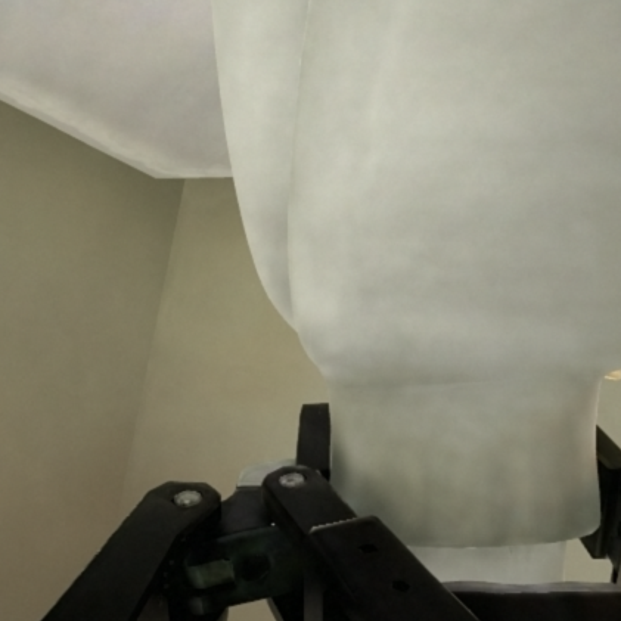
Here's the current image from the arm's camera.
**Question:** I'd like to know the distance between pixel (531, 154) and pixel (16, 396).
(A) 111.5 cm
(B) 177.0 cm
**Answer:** A

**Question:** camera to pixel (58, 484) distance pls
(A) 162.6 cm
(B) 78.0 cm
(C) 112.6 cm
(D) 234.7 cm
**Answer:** C

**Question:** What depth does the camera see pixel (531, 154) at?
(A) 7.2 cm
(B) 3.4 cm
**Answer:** A

